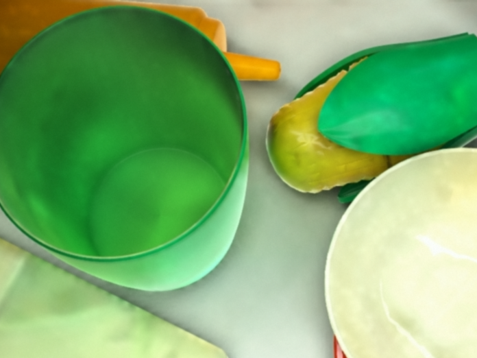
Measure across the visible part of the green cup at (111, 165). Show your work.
Actual size ≈ 8.0 cm
Edges: (77, 268), (163, 12)
Size in the image = √((163 - 77)² + (268 - 12)²) = 270 px
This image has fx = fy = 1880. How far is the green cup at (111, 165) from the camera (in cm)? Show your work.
Depth = focal length · actual size / size in the image = 1880 · 8.0 / 270 = 55.7 cm
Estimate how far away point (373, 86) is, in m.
0.562
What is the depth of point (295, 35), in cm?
61.8
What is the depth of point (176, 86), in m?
0.578
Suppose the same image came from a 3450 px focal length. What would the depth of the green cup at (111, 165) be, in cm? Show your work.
Depth = focal length · actual size / size in the image = 3450 · 8.0 / 270 = 102.2 cm
